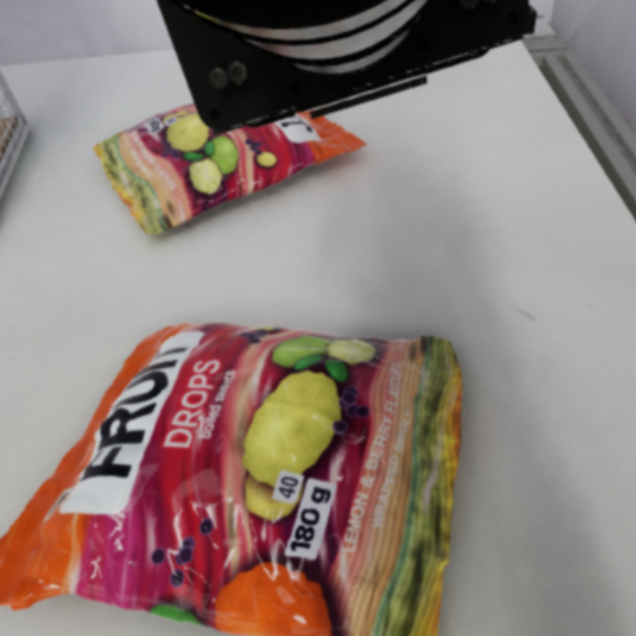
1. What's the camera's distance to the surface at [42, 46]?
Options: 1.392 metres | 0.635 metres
0.635 metres
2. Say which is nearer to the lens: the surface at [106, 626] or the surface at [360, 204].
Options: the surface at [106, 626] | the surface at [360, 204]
the surface at [106, 626]
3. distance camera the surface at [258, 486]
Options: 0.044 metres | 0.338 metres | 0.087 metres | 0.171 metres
0.171 metres
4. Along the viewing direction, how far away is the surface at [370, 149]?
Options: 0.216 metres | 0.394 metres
0.394 metres
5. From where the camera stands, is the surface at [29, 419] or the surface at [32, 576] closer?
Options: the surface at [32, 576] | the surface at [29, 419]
the surface at [32, 576]
